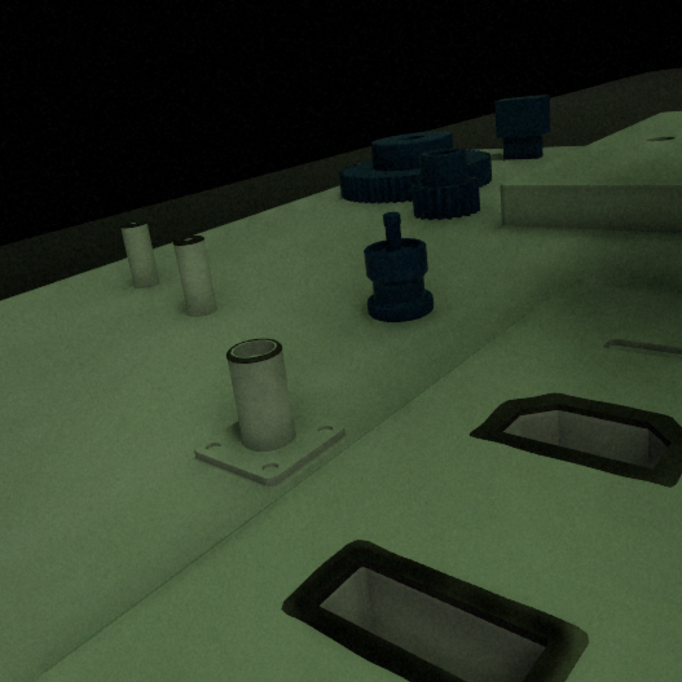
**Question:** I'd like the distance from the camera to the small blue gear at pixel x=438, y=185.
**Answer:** 23.9 cm

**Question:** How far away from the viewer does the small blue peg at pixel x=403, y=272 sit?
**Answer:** 15.2 cm

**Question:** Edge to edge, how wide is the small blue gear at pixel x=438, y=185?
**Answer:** 2.2 cm

